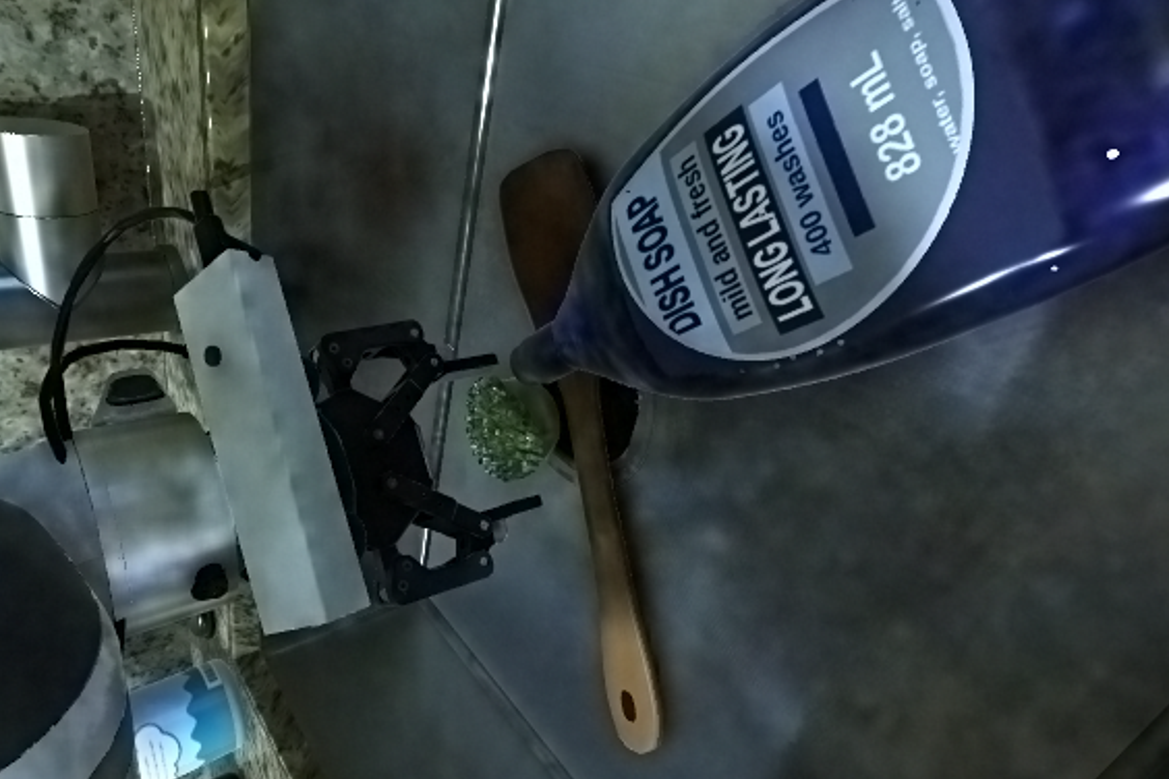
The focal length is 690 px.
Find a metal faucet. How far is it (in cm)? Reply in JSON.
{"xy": [46, 156], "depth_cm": 33.3}
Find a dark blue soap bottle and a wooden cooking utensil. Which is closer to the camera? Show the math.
Dark blue soap bottle: at (950, 139), depth ≈ 17.5 cm
Wooden cooking utensil: at (614, 587), depth ≈ 38.6 cm
Depths: 17.5 < 38.6
Answer: dark blue soap bottle
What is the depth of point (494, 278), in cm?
43.0
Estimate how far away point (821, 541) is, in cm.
29.0
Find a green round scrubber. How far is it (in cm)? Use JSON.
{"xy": [504, 409], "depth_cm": 39.6}
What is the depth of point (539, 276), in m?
0.39
